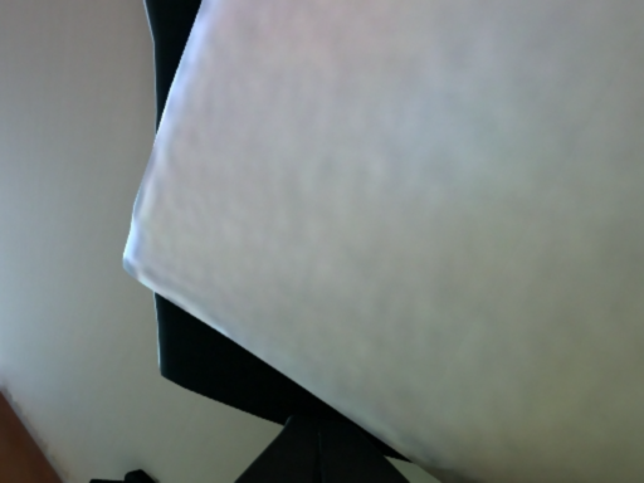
How far away does pixel x=28, y=482 sit from the point where this was shot?
0.326 m.
Tell me which of pixel x=335, y=453 and pixel x=13, y=401 sits nearer to the lens.
Pixel x=335, y=453.
How distant is pixel x=201, y=181 from pixel x=22, y=409?
0.383 m.
Estimate the camera's range to pixel x=259, y=460.
0.064 m.
Distance of pixel x=22, y=409 from the lens?
0.326 m.
Estimate depth: pixel x=434, y=53.
0.047 m.
Estimate the true distance between pixel x=28, y=482 and pixel x=434, y=53.
0.453 m.
I want to know how far pixel x=201, y=181 is from the camera.
0.072 m.
